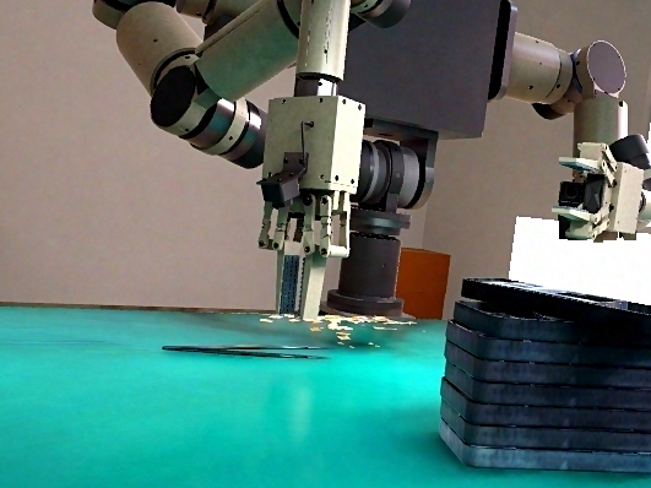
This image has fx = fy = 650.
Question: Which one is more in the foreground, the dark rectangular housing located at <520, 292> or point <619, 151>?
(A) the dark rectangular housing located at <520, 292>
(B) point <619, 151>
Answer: (A) the dark rectangular housing located at <520, 292>

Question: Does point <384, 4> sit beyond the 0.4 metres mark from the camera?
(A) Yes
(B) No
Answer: (A) Yes

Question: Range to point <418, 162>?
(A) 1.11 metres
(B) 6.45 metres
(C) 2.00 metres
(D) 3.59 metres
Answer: (A) 1.11 metres

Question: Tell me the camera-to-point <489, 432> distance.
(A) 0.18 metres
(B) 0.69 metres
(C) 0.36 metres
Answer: (C) 0.36 metres

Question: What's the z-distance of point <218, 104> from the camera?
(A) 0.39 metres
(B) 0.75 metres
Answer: (B) 0.75 metres

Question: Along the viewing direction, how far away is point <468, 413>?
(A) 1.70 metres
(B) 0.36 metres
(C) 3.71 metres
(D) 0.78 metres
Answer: (B) 0.36 metres

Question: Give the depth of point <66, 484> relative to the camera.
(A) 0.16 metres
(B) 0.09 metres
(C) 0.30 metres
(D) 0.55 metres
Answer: (C) 0.30 metres

